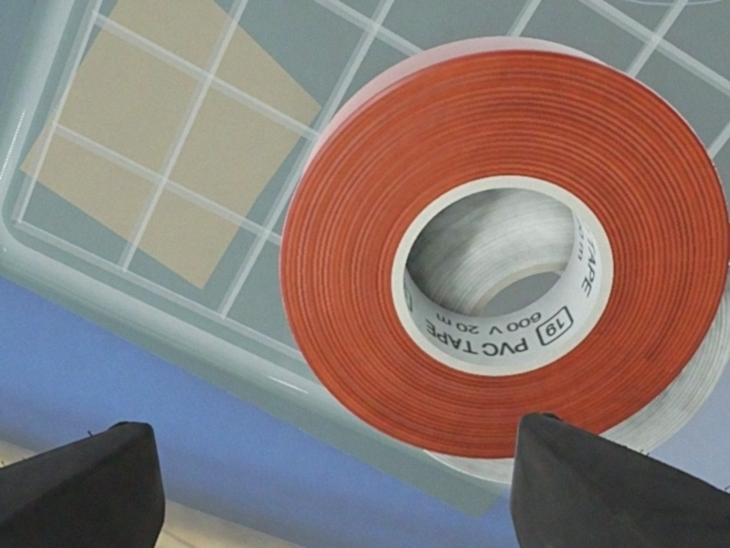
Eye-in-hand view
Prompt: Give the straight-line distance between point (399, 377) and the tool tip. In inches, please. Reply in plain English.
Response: The distance separating point (399, 377) from the fingertips is 1.8 in.

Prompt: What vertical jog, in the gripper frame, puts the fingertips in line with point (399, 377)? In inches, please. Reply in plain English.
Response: The TCP, moving up or down in the end effector's frame to center on point (399, 377), needs to go 0.8 in down.

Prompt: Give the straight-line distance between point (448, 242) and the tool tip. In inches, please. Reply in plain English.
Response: The distance separating point (448, 242) from the fingertips is 2.4 in.

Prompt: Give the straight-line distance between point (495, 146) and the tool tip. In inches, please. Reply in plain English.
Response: The distance separating point (495, 146) from the fingertips is 2.0 in.

